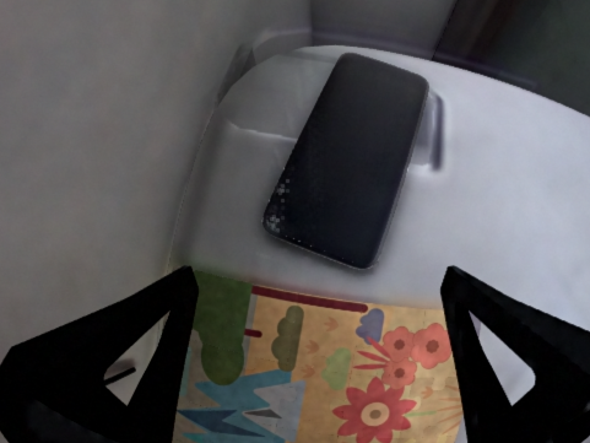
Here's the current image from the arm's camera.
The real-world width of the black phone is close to 83 mm.
